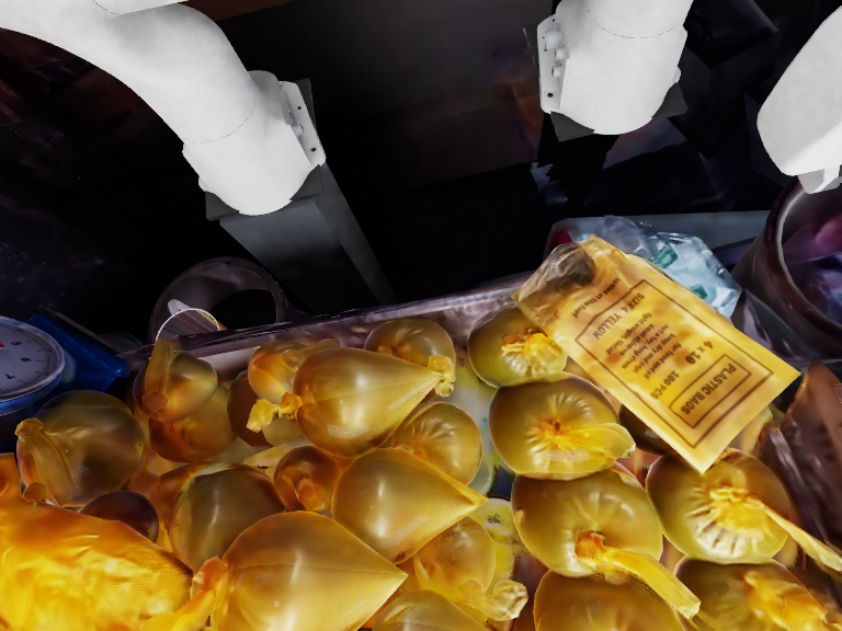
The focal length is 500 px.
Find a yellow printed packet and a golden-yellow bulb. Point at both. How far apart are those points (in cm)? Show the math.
Yellow printed packet: at (588, 303), depth ≈ 54.2 cm
Golden-yellow bulb: at (327, 399), depth ≈ 50.6 cm
Difference across the image ≈ 29.5 cm
Depth difference = 54.2 - 50.6 = 3.6 cm
Total distance = √(difference across the image² + depth difference²) = √(29.5² + 3.6²) = 29.7 cm
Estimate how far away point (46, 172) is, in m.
1.458
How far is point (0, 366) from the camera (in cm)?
54.8
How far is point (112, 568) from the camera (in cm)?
42.6
